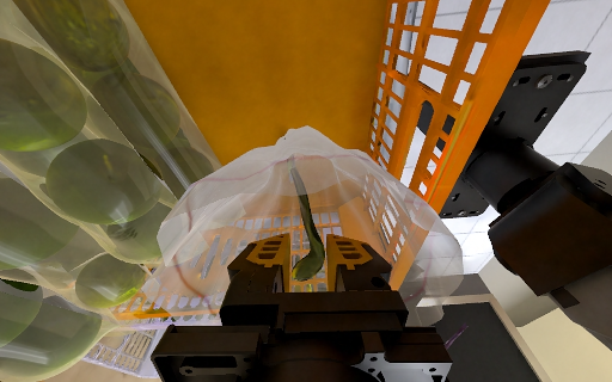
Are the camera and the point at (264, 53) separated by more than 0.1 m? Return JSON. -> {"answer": true}
